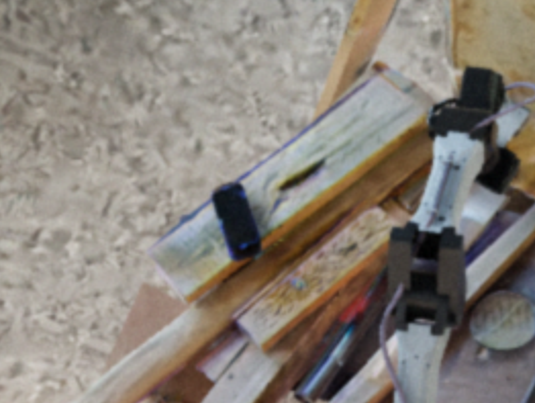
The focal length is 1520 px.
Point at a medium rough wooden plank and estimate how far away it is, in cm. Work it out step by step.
Location: (352, 248)
Edges: (248, 337), (406, 205)
Apparent size = √((406 - 248)² + (337 - 205)²) = 206 px
Physical size ≈ 31.1 cm
Distance from the camera = focal length × physical size / apparent size = 1520 × 31.1 / 206 = 229.5 cm
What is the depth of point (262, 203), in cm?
222.1
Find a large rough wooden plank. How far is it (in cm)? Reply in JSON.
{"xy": [391, 117], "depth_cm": 226.5}
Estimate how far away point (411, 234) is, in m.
1.882
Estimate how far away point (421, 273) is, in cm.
192.2
